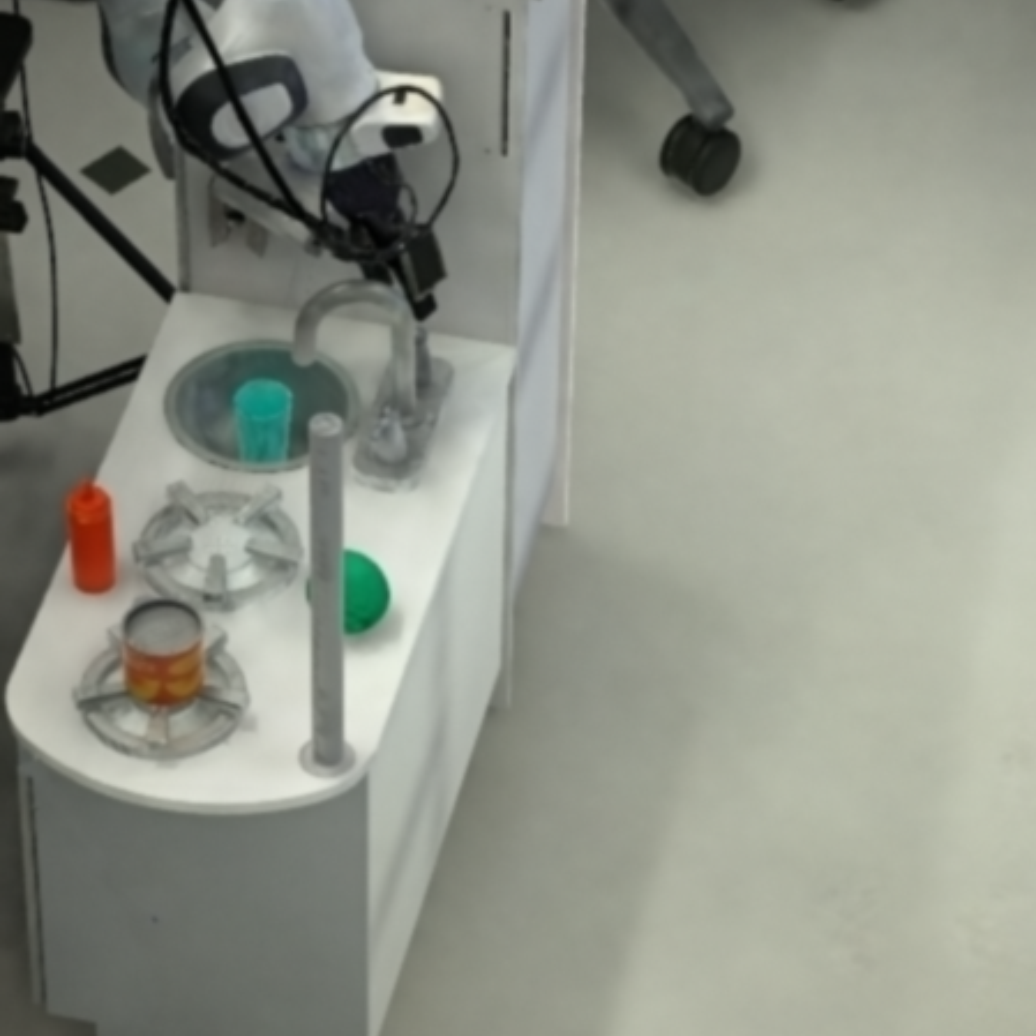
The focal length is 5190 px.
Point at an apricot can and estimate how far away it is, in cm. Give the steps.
Location: (139, 681)
Endpoints: (122, 673), (205, 670)
Span in pixels = √((205 − 122)² + (673 − 670)²) = 83 px
Actual span ≈ 6.4 cm
Distance = focal length × actual span / span in pixels = 5190 × 6.4 / 83 = 400.2 cm
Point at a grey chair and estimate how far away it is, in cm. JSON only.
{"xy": [702, 153], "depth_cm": 524.9}
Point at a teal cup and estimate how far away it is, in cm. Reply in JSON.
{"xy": [261, 439], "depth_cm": 435.9}
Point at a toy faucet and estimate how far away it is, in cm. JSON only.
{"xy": [374, 294], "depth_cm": 423.2}
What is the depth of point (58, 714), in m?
4.09
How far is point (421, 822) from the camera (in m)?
4.40
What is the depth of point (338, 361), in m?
4.41
